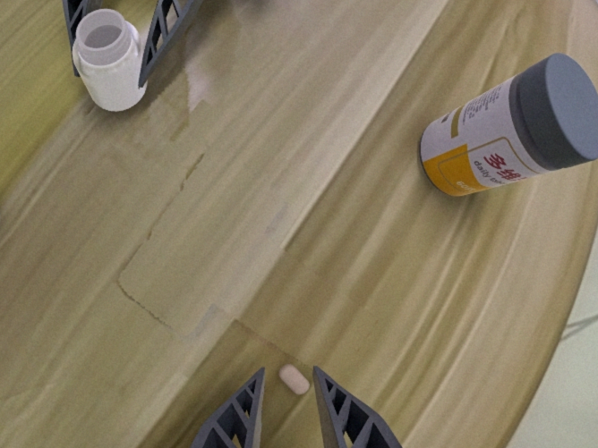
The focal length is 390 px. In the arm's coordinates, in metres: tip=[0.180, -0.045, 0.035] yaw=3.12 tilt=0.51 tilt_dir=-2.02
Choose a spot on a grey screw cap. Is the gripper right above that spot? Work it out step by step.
Grey screw cap: at (551, 111)
Spot straight below the gripper: (262, 342)
Offset right in the image ≈ 0.099 m
Offset up in the image ≈ 0.099 m
Image right, in the arm's axes = (cos(yaw), sin(yaw)) = (cos(3.12), sin(3.12)) = (-1.000, 0.022)
Image up, in the arm's axes = (-sin(yaw), cos(yaw)) = (-0.022, -1.000)
Move = offset right * image right + offset up * image up = 0.099 * (-1.000, 0.022) + 0.099 * (-0.022, -1.000) = (-0.101, -0.097) m
Target = tip + move = (0.180, -0.045) + (-0.101, -0.097) = (0.079, -0.142) m
Distance to move = sqrt((-0.101)^2 + (-0.097)^2) = 0.140 m
Lined up (within 0.02 m)? 0.140 >= 0.02, so no
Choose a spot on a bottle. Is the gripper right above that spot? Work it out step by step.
Bottle: at (460, 167)
Spot straight below the gripper: (262, 342)
Offset right in the image ≈ 0.103 m
Offset up in the image ≈ 0.091 m
Image right, in the arm's axes = (cos(yaw), sin(yaw)) = (cos(3.12), sin(3.12)) = (-1.000, 0.022)
Image up, in the arm's axes = (-sin(yaw), cos(yaw)) = (-0.022, -1.000)
Move = offset right * image right + offset up * image up = 0.103 * (-1.000, 0.022) + 0.091 * (-0.022, -1.000) = (-0.105, -0.089) m
Target = tip + move = (0.180, -0.045) + (-0.105, -0.089) = (0.075, -0.134) m
Distance to move = sqrt((-0.105)^2 + (-0.089)^2) = 0.138 m
Lined up (within 0.02 m)? 0.138 >= 0.02, so no
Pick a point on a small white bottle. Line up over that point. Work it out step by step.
Small white bottle: at (117, 56)
Spot straight below the gripper: (262, 342)
Offset right in the image ≈ -0.073 m
Offset up in the image ≈ 0.128 m
Image right, in the arm's axes = (cos(yaw), sin(yaw)) = (cos(3.12), sin(3.12)) = (-1.000, 0.022)
Image up, in the arm's axes = (-sin(yaw), cos(yaw)) = (-0.022, -1.000)
Move = offset right * image right + offset up * image up = -0.073 * (-1.000, 0.022) + 0.128 * (-0.022, -1.000) = (0.070, -0.130) m
Target = tip + move = (0.180, -0.045) + (0.070, -0.130) = (0.250, -0.175) m
Distance to move = sqrt(0.070^2 + (-0.130)^2) = 0.148 m
Lined up before the move (within 0.02 m)? 0.148 >= 0.02, so no
